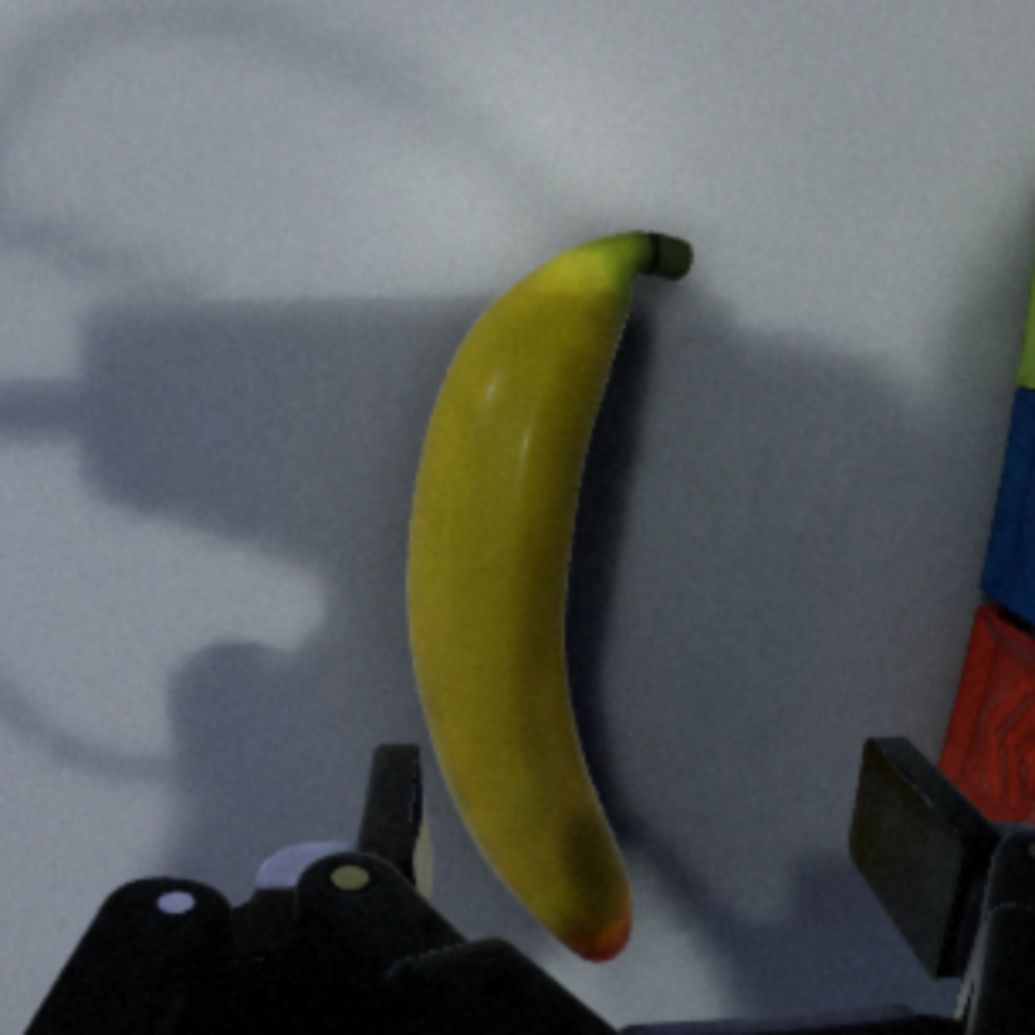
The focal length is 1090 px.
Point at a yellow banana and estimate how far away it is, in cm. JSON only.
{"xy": [495, 610], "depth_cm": 22.5}
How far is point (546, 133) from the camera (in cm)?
23.4
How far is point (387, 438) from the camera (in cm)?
25.4
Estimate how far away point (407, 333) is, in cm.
24.7
